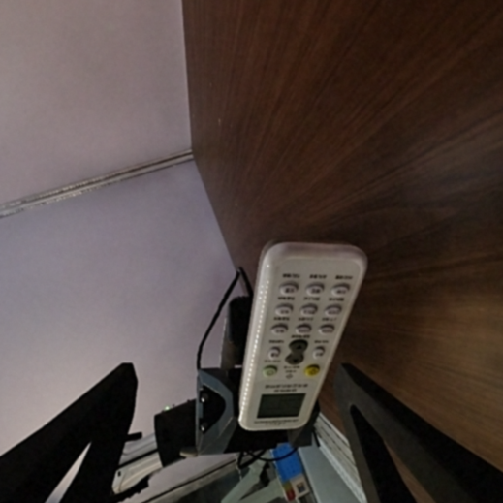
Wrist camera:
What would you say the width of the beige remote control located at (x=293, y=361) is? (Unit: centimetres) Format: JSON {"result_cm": 4.9}
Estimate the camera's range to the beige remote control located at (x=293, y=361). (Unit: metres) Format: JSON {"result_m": 0.123}
